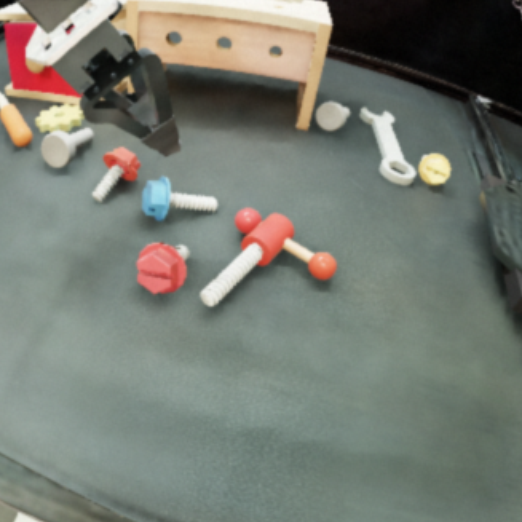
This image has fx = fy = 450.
the red headed screw at pixel <163, 267> z-depth:
0.272m
the red headed screw at pixel <163, 267> grasp width:
0.032m
which farther the wooden bench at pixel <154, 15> or the blue headed toy screw at pixel <160, 201>:
the wooden bench
